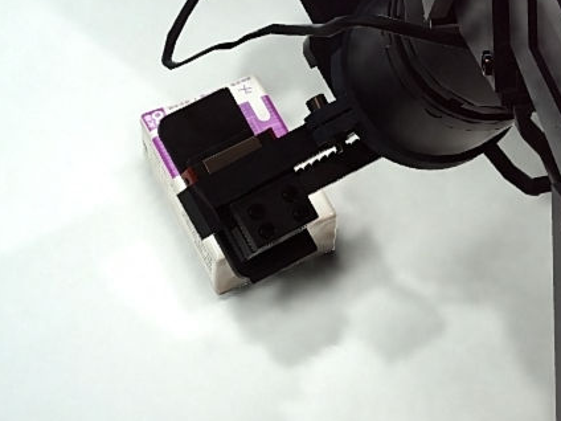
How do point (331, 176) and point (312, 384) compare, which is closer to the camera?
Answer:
point (331, 176)
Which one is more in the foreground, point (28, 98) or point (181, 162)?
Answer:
point (181, 162)
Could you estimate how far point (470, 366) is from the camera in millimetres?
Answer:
746
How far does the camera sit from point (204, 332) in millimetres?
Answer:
752
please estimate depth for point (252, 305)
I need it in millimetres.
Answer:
759
